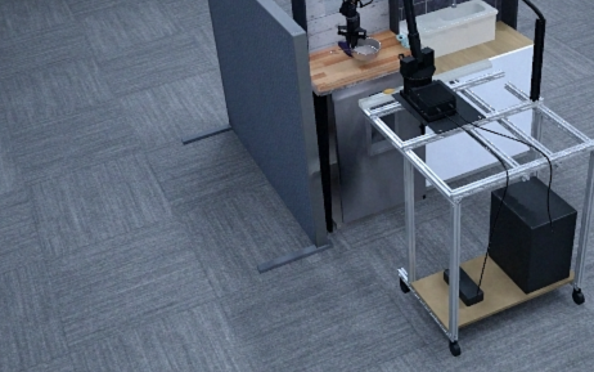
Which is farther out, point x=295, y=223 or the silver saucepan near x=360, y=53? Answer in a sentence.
Between point x=295, y=223 and the silver saucepan near x=360, y=53, the object deeper in the scene is point x=295, y=223.
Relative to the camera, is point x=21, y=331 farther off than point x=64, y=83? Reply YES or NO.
NO
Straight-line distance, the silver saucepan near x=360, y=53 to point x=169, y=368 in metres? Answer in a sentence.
A string stretched from the silver saucepan near x=360, y=53 to point x=169, y=368 would measure 1.14 meters.
